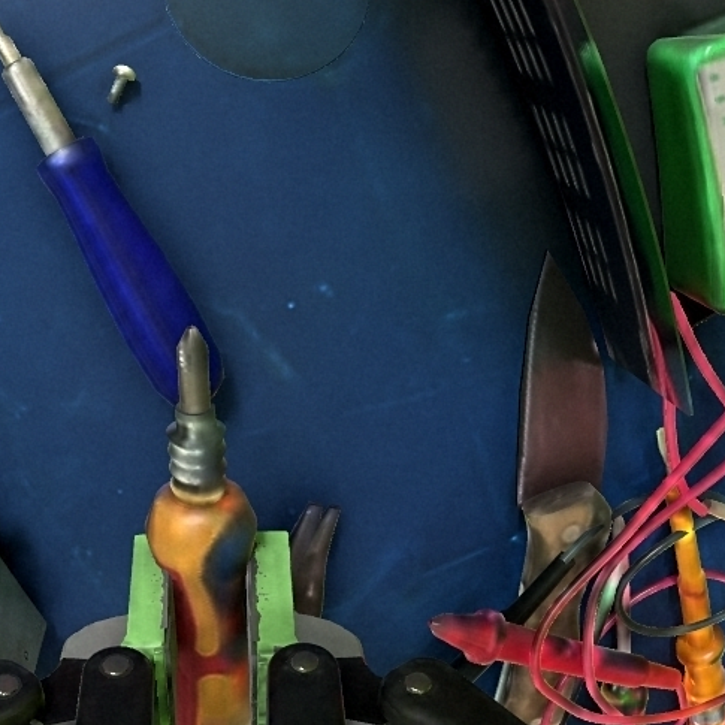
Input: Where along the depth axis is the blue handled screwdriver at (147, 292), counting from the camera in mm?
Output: The blue handled screwdriver at (147, 292) is at a depth of 157 mm.
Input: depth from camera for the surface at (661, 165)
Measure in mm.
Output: The distance between the lens and the surface at (661, 165) is 181 mm.
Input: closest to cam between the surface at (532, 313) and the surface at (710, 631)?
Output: Looking at the surface at (532, 313) and the surface at (710, 631), the camera sits closer to the surface at (532, 313).
